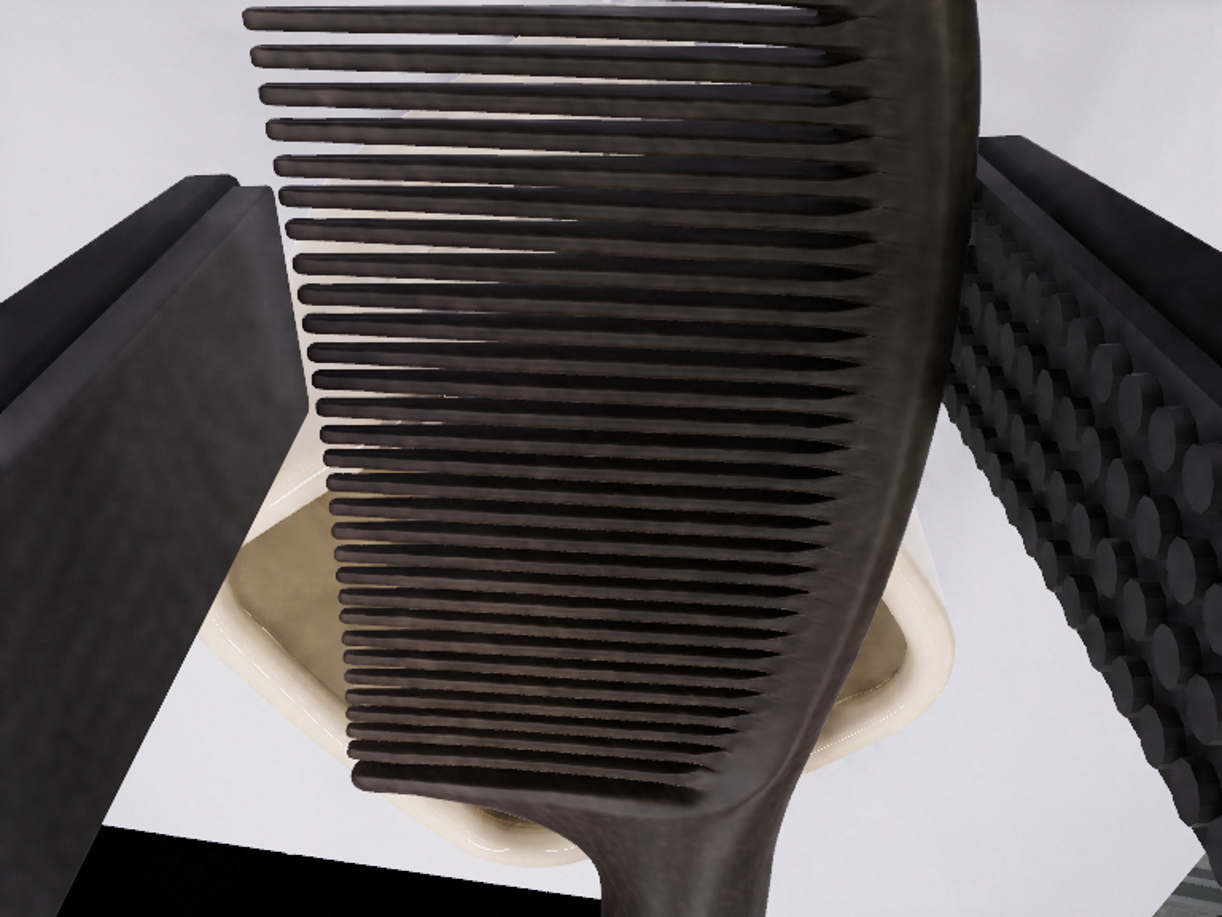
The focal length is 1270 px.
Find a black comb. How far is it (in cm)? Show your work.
Location: (624, 460)
Endpoints: (323, 458), (927, 458)
Apparent size = 927 - 323 = 604 px
Physical size ≈ 5.0 cm
Depth = focal length × physical size / apparent size = 1270 × 5.0 / 604 = 10.5 cm
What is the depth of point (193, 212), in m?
0.093
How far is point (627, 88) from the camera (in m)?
0.089
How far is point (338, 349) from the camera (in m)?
0.102
